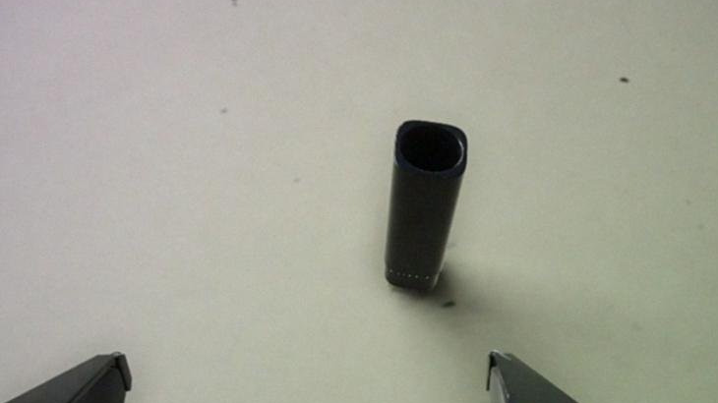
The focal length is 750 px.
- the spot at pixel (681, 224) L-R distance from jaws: 66 mm to the right.
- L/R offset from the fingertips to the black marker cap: 15 mm to the right.
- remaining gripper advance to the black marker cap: 23 mm.
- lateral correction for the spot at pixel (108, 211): 43 mm to the left.
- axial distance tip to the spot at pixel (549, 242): 47 mm.
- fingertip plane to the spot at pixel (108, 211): 49 mm.
